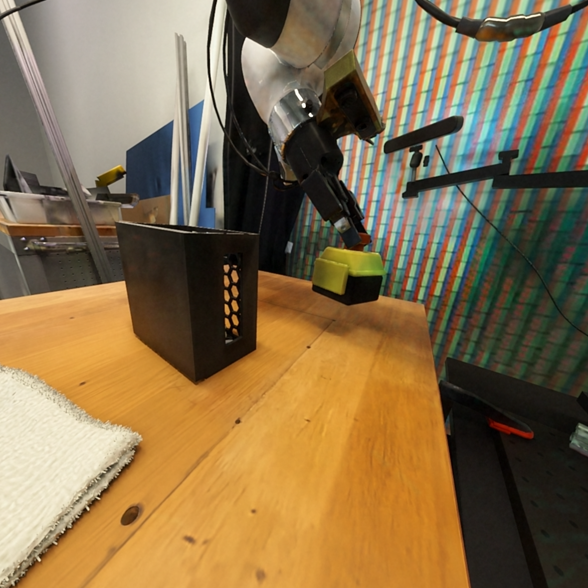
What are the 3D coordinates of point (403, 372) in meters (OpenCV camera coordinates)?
(0.123, 0.089, 0.235)

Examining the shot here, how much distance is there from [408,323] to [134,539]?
393mm

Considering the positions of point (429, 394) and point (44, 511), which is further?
point (429, 394)

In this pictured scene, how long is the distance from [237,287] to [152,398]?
0.423 feet

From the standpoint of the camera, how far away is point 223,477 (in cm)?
12.5

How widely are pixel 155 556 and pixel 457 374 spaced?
0.494 metres

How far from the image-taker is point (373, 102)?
292 mm

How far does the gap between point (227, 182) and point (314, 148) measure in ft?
2.130

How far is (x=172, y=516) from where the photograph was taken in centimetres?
10.7

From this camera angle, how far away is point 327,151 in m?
0.290

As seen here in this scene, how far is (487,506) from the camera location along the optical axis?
0.205 metres

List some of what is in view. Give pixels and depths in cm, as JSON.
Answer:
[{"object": "black container", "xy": [153, 270], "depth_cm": 19.2}, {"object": "emergency stop button", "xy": [344, 281], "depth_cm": 27.3}, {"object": "white towel", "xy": [25, 424], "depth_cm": 12.9}]

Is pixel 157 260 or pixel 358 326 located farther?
pixel 358 326

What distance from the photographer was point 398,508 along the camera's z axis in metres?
0.117

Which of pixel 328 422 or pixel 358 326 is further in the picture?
pixel 358 326

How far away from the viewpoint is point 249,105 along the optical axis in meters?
0.742

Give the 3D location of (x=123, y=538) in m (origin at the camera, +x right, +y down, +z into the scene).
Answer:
(-0.080, 0.115, 0.098)

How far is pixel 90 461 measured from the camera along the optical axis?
0.113 metres
